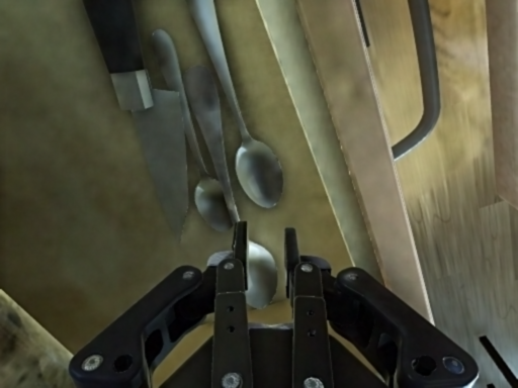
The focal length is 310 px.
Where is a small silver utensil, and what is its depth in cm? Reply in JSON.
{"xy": [209, 207], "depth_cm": 24.4}
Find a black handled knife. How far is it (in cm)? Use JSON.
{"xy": [164, 151], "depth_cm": 21.9}
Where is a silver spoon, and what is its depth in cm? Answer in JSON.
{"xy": [250, 159], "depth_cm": 22.5}
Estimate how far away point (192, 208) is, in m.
0.248
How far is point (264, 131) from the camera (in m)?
0.219
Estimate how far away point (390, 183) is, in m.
0.127
